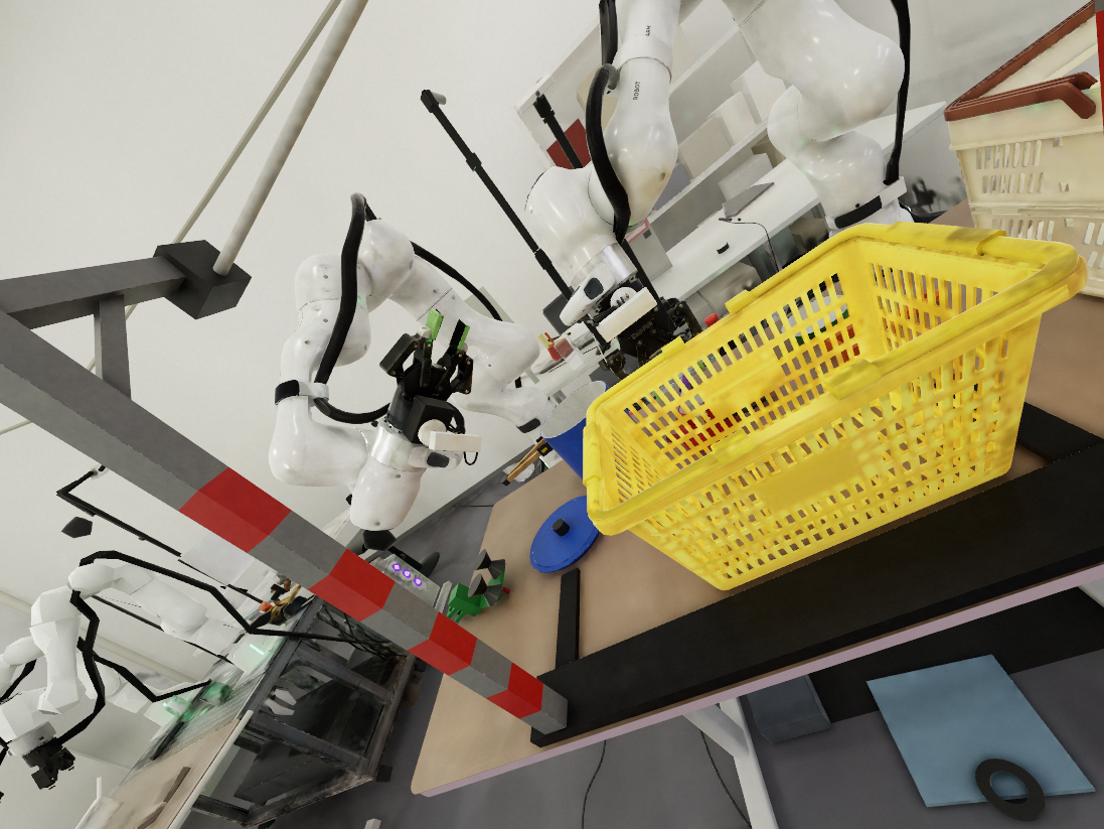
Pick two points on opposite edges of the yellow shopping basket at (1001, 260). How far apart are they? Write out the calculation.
Physical span: about 28.6 cm
Edges: (786, 266), (892, 520)
Span in pixels = sqrt((892 - 786)^2 + (520 - 266)^2) = 275 px
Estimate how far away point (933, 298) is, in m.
0.35
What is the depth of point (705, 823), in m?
1.04
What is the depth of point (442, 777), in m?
0.52
